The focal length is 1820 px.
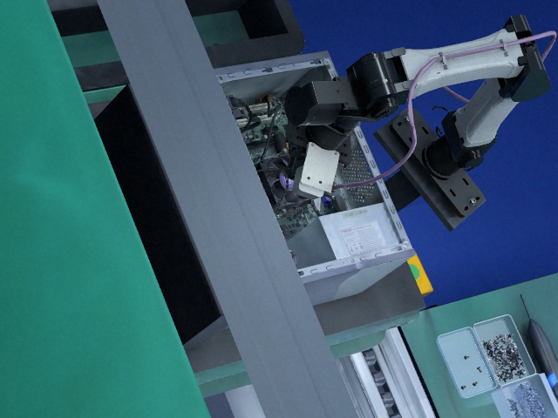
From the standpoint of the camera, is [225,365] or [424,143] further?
[424,143]

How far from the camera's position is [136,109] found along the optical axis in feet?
8.607

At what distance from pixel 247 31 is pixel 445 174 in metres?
0.432

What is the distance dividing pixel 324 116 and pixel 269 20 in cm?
52.7

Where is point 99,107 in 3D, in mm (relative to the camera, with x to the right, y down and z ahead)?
(-275, -156, 2793)

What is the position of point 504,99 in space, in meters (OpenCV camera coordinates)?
(0.341, -0.166, 2.750)

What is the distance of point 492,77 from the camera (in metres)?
2.659

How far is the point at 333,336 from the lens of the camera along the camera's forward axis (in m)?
2.846

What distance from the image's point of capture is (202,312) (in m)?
2.581

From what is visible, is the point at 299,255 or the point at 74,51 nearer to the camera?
the point at 299,255

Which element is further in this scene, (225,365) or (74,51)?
(74,51)

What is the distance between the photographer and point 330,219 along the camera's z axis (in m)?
2.725

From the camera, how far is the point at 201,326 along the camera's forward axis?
258.9cm

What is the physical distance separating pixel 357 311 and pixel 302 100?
0.438 metres

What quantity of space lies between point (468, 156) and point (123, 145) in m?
0.599

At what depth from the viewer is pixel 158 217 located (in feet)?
8.623

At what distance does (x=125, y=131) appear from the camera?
2.656 meters
